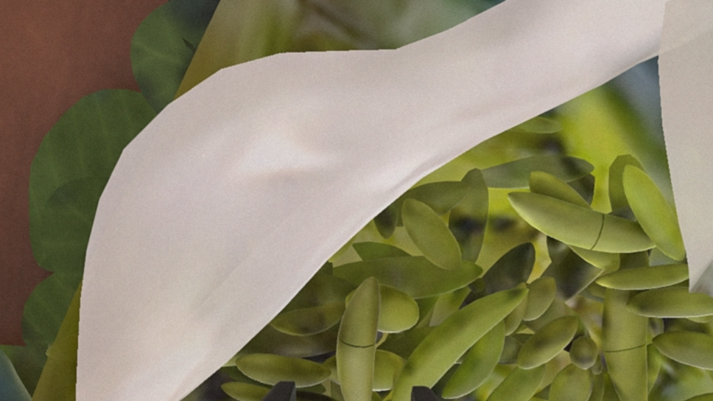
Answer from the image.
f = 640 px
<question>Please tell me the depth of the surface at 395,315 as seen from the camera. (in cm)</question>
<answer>13.8 cm</answer>
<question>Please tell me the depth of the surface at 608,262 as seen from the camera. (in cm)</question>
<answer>14.7 cm</answer>
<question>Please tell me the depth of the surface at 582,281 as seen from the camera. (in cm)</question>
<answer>15.5 cm</answer>
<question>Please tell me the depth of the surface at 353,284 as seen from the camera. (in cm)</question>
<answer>14.4 cm</answer>
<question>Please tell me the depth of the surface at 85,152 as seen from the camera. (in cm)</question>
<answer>19.2 cm</answer>
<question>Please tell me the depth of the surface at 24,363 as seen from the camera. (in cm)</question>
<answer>21.1 cm</answer>
